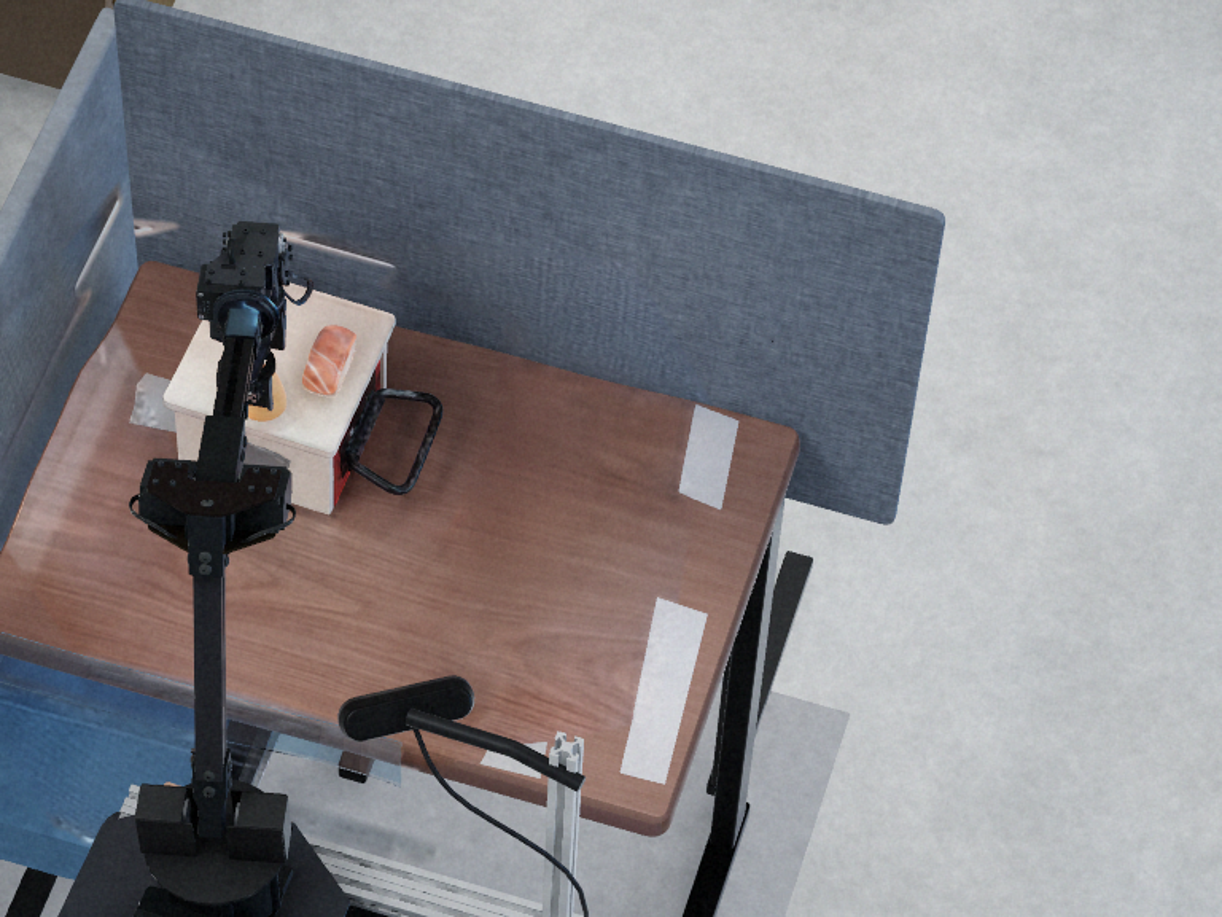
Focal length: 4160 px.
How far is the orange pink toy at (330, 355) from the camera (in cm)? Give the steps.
Actual size ≈ 6.0 cm
Edge pixels: (318, 394), (340, 326)
Size in pixels = √((340 − 318)² + (394 − 326)²) = 71 px
Distance from the camera = focal length × actual size / size in pixels = 4160 × 6.0 / 71 = 351.5 cm
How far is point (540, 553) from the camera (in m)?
3.321
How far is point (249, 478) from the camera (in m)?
2.902
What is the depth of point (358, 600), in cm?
328.9
